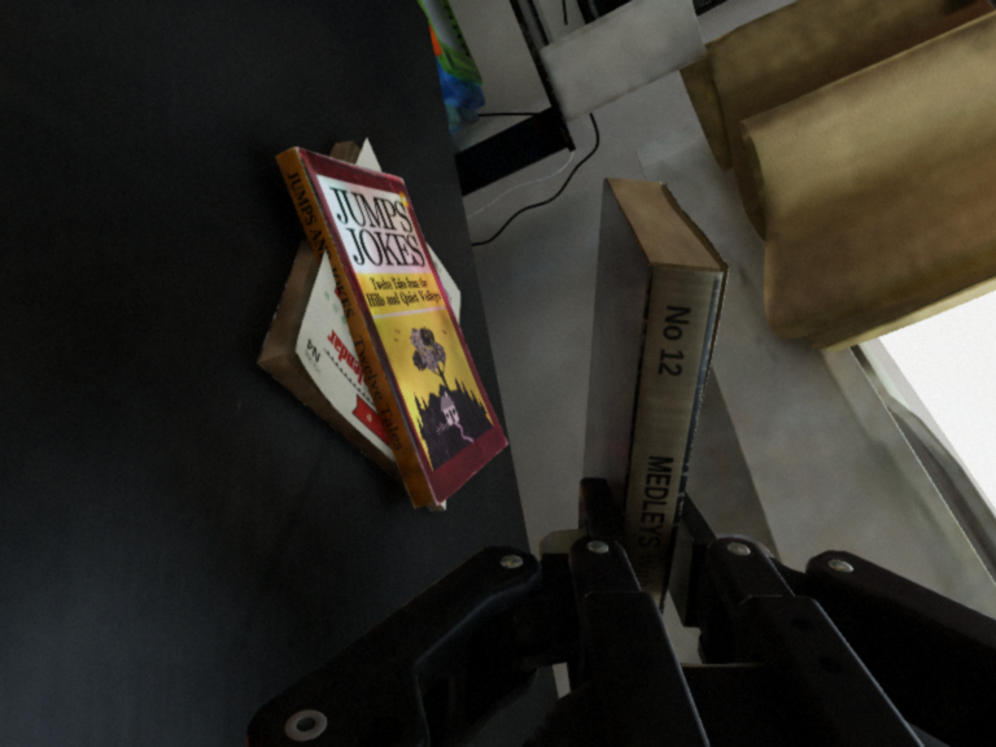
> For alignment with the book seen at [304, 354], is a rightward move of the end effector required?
no
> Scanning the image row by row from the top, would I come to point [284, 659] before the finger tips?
no
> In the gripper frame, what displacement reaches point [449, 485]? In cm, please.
left by 6.8 centimeters; down by 4.8 centimeters; forward by 13.3 centimeters
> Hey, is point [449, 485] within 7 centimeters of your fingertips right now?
no
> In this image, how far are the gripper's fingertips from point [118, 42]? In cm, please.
~26.2 centimeters
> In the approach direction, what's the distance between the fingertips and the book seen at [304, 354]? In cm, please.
~8.5 centimeters
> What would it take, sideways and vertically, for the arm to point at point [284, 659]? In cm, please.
left by 11.3 centimeters; down by 6.8 centimeters
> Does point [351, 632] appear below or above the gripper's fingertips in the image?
below
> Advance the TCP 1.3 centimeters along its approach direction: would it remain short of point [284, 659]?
yes
